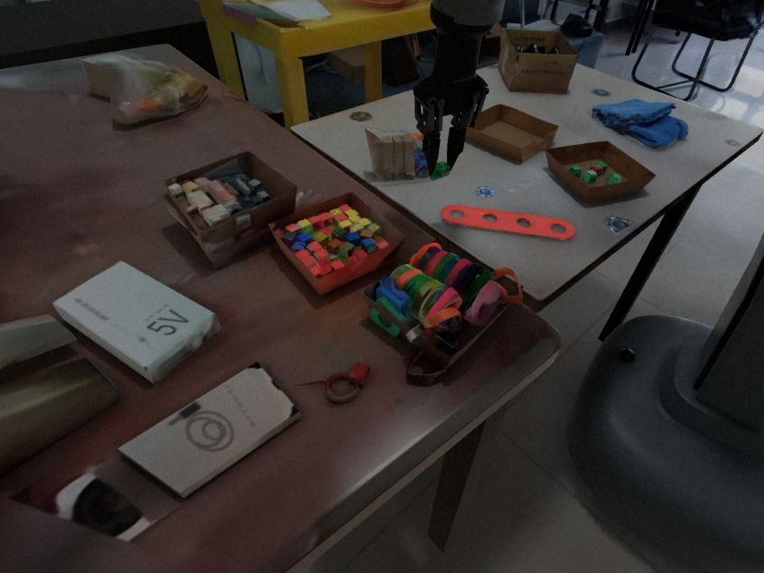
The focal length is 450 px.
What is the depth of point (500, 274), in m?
0.53
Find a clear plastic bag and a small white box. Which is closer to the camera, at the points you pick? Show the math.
Clear plastic bag: at (134, 93), depth ≈ 80.0 cm
Small white box: at (152, 320), depth ≈ 47.3 cm
Compare the depths: 47.3 < 80.0
Answer: small white box
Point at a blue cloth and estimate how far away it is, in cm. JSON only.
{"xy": [646, 124], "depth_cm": 92.3}
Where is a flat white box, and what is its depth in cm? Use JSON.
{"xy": [219, 426], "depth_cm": 41.0}
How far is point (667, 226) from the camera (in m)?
1.14
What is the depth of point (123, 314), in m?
0.47
